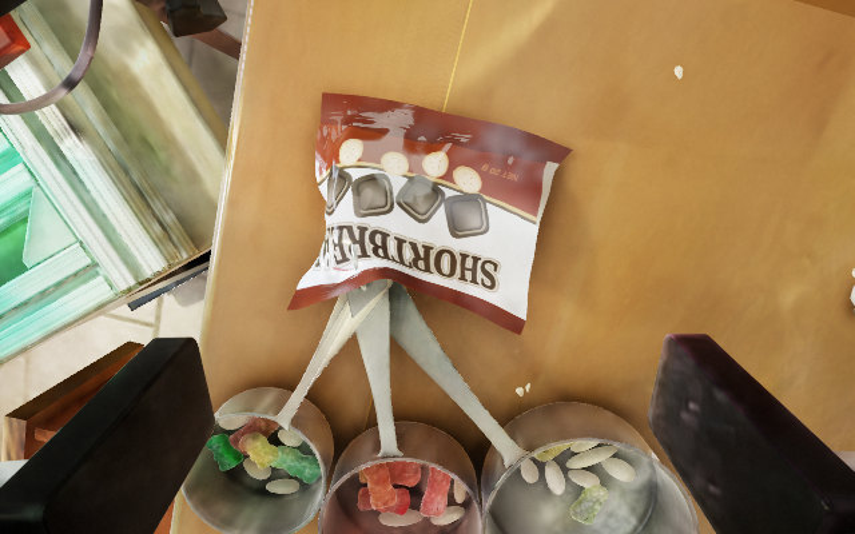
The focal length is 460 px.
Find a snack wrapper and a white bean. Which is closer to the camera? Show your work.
Snack wrapper: pixel (421, 219), depth ~ 16.4 cm
White bean: pixel (621, 473), depth ~ 20.9 cm
Compare the depths: 16.4 < 20.9
Answer: snack wrapper
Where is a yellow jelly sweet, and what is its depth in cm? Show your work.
Pixel: (251, 445)
Edges: (245, 435), (273, 463)
Apparent span = sqrt((273 - 245)**2 + (463 - 435)**2) = 40 px
Physical span ~ 1.9 cm
Depth = focal length * physical span / apparent span = 460 * 1.9 / 40 = 21.9 cm
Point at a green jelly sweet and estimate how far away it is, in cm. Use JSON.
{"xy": [289, 459], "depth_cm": 21.4}
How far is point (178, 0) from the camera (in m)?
0.298
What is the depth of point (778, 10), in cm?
17.9
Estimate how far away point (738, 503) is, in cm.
6.5
